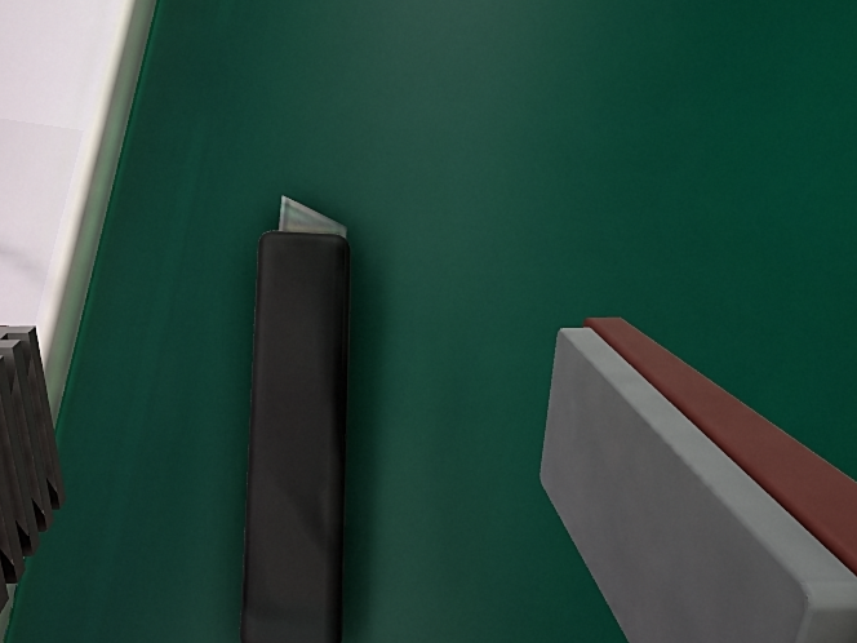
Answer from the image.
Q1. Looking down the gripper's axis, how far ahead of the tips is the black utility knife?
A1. ~8.5 centimeters

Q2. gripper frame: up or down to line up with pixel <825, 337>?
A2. down

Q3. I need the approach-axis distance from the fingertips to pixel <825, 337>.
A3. ~10.4 centimeters

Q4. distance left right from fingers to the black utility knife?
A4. left by 0.5 centimeters

